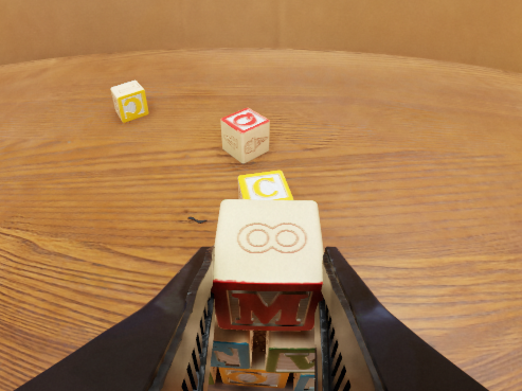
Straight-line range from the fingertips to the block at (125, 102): 271 millimetres.
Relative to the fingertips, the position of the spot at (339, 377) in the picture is lower.
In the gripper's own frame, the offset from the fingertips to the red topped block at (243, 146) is 20 millimetres left, 42 millimetres down and 167 millimetres forward.
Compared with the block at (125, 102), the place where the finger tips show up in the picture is lower.
